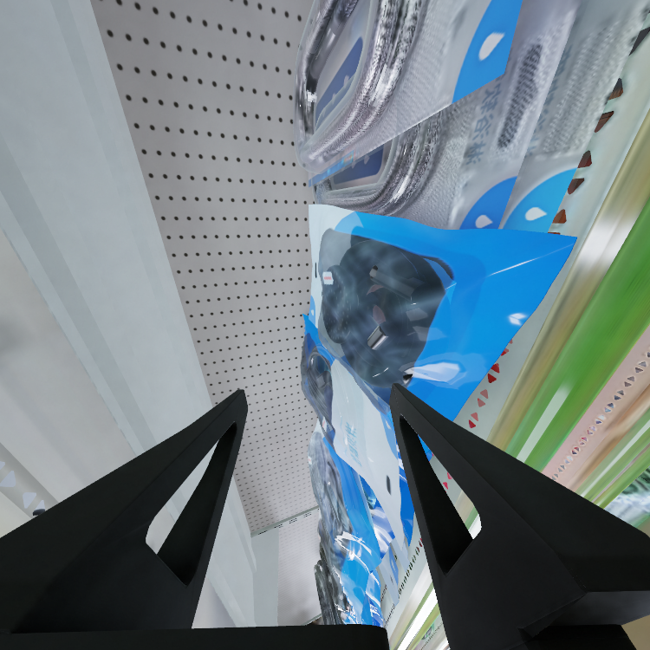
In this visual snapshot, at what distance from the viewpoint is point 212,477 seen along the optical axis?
8.3 centimetres

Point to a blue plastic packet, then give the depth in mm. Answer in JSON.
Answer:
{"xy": [397, 289], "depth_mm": 127}

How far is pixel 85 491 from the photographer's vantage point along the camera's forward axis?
47 millimetres

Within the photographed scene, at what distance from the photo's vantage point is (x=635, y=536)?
3.4cm

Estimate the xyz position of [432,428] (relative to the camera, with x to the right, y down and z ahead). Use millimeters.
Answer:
(35, 38, 68)

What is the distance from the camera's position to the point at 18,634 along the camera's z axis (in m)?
0.027

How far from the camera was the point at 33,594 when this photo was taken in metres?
0.030

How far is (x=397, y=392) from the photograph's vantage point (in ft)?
0.323

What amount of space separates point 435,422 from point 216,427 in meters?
0.077

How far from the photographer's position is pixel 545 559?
0.034 meters

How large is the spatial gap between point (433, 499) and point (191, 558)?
86mm

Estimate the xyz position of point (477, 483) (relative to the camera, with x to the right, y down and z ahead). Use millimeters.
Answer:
(36, 41, 49)

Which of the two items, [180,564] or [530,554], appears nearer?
[530,554]

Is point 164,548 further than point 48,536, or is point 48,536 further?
point 164,548

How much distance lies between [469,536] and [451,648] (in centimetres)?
2.8

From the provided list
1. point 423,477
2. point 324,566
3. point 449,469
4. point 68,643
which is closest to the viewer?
point 68,643

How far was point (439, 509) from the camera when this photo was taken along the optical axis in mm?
74

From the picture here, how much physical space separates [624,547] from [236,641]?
0.202ft
